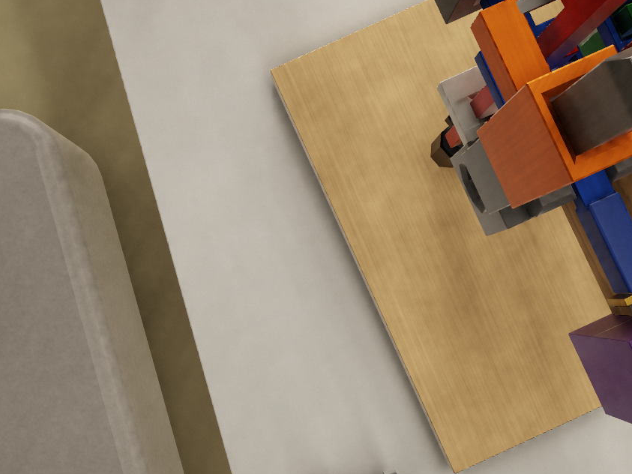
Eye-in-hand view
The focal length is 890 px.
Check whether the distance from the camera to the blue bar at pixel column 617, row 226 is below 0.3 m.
yep
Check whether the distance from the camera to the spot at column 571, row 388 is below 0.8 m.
yep
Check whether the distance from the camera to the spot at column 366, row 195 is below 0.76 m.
yep
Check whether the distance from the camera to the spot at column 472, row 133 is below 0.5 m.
yep
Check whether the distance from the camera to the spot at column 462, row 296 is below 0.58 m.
yep
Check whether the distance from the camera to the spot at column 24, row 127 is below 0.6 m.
nope
